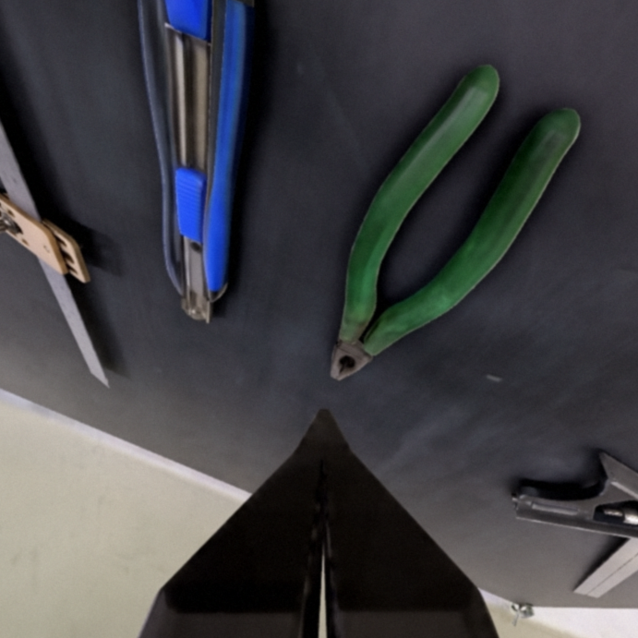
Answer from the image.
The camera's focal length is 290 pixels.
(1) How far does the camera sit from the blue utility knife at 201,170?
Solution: 13 cm
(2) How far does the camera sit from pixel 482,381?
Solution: 17 cm
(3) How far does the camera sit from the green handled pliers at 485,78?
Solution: 8 cm
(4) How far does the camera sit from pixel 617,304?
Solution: 12 cm
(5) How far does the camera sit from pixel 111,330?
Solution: 26 cm
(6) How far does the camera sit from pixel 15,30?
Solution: 13 cm
